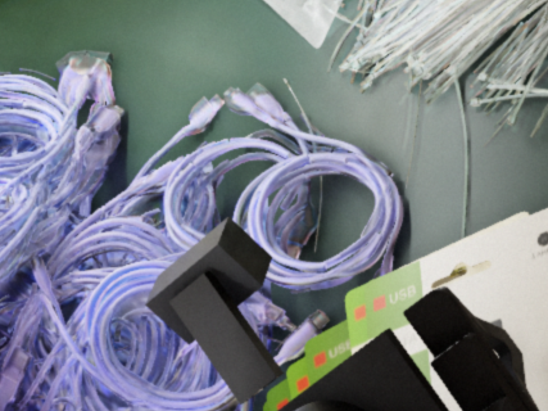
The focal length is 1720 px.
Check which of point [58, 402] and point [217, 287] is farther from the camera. point [58, 402]
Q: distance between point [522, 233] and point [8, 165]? 30.1 cm
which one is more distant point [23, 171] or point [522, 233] point [23, 171]
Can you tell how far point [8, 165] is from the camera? 92.3 cm
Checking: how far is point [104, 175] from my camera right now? 101.1 cm
